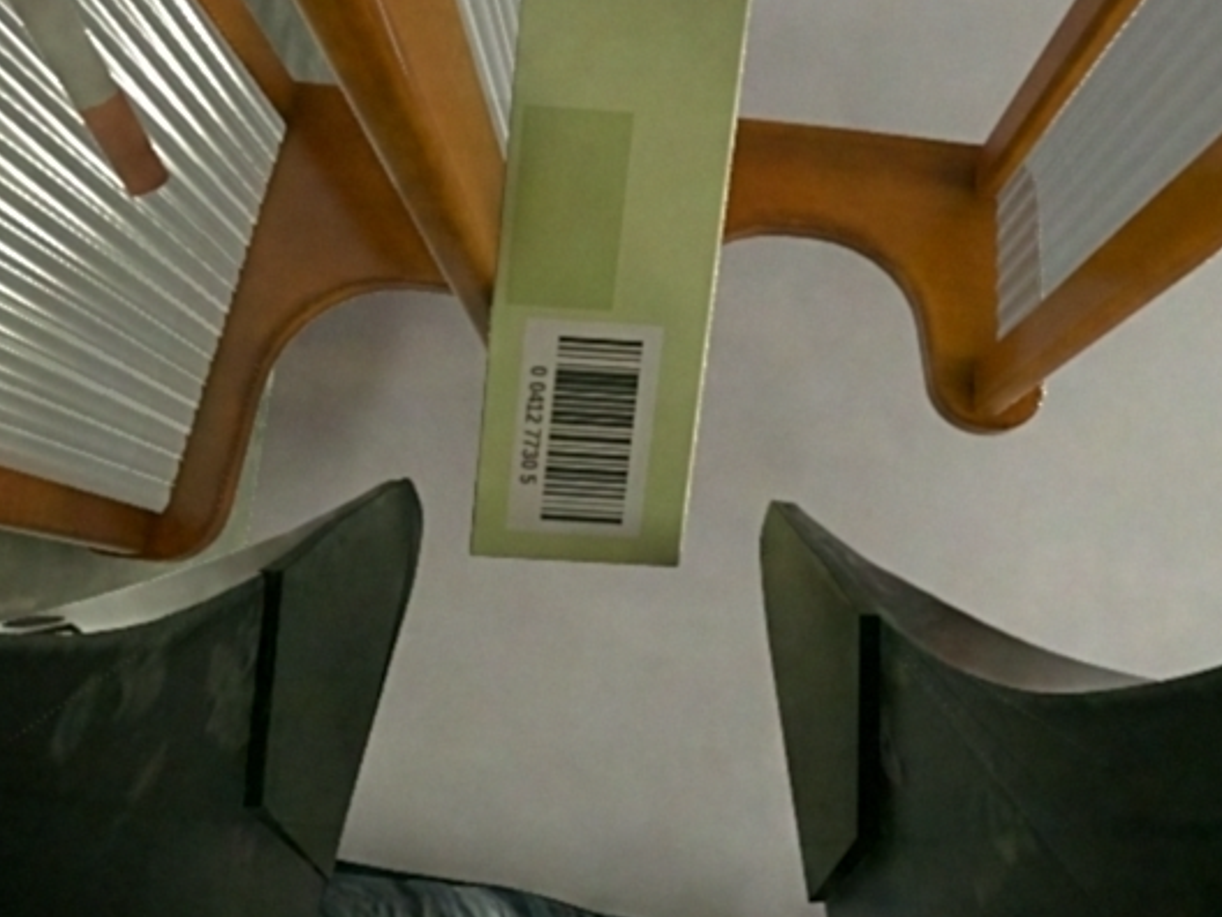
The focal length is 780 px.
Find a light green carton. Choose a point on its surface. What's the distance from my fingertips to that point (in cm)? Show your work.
Where the fingertips would meet: at (596, 481), depth: about 14.3 cm
Light green carton: at (642, 258), depth: about 12.1 cm
Forward = object depth - fingertip depth = 12.1 - 14.3 = -2.2 cm
Right of the fingertips: about 0.8 cm
Down from the fingertips: about -3.7 cm
Total distance = sqrt(forward^2 + right^2 + down^2) = sqrt((-2.2)^2 + 0.8^2 + (-3.7)^2) = 4.4 cm
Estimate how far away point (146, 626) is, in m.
0.070
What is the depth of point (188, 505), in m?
0.256
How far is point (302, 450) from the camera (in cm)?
37.3
